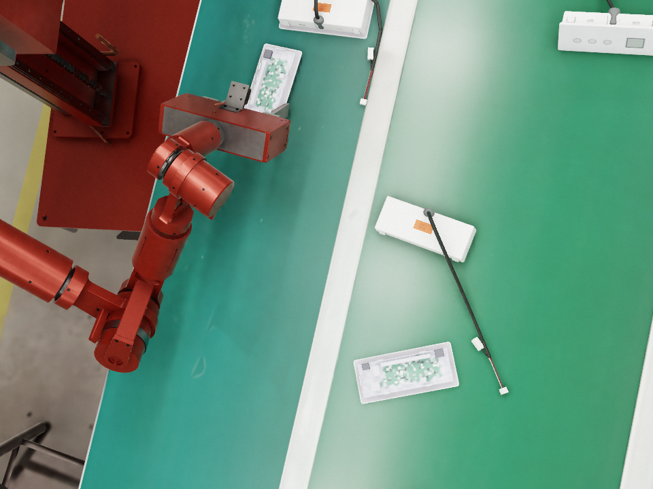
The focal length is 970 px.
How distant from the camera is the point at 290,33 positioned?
147.9cm

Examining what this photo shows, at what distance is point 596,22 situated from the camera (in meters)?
1.330

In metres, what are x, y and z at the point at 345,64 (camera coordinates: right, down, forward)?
(0.028, -0.268, 1.451)

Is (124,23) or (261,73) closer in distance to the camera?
(261,73)

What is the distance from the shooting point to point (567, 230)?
134.5cm

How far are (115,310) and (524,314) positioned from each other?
557mm

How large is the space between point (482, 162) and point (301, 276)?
1.000ft

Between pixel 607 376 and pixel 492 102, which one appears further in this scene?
pixel 492 102

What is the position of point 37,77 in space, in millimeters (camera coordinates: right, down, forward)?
(-524, -304, 1747)

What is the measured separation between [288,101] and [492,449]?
58.3 cm

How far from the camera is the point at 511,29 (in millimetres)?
1409

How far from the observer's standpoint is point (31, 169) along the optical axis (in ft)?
7.941

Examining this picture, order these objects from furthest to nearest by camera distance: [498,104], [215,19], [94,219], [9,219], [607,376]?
[9,219] → [94,219] → [215,19] → [498,104] → [607,376]

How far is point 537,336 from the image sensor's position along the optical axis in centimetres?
133.1

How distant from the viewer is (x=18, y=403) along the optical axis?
2.327 m

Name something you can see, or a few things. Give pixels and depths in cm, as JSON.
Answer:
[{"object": "cable", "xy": [483, 345], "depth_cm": 133.9}]

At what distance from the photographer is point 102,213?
6.757 feet

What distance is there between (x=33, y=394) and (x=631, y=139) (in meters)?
1.569
